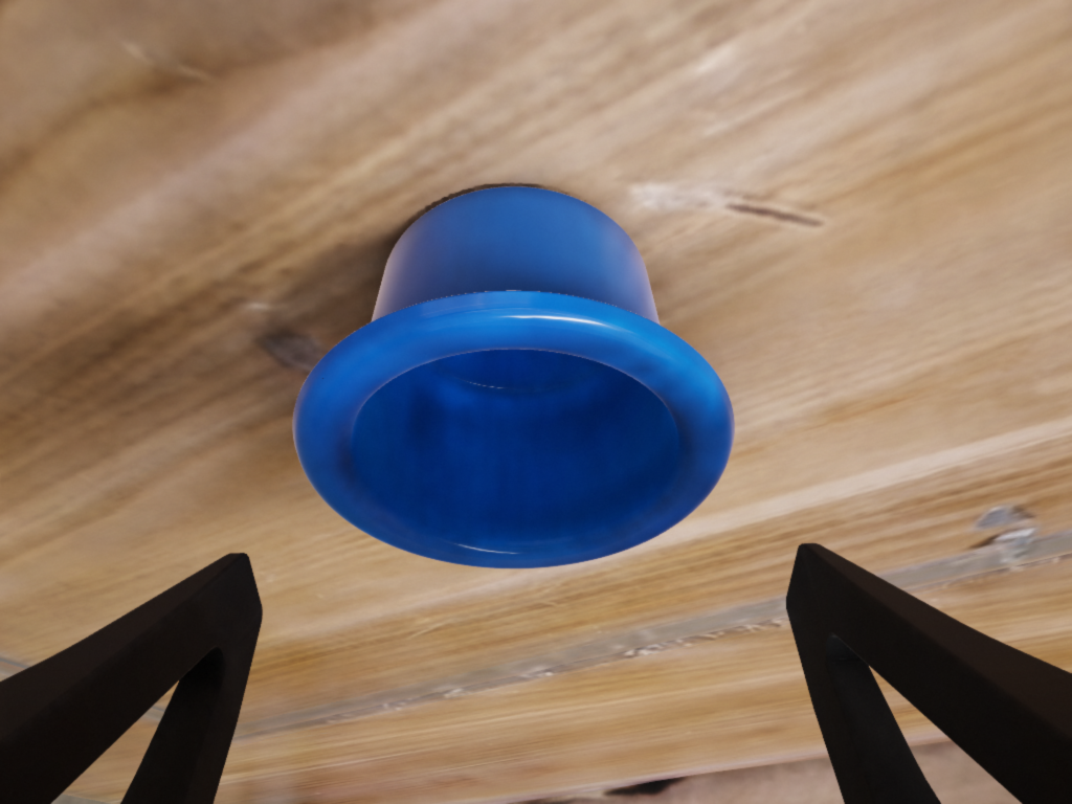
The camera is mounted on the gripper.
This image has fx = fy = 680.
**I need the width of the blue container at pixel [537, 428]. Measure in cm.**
around 7.1 centimeters

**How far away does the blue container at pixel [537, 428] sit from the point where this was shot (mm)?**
around 164 millimeters

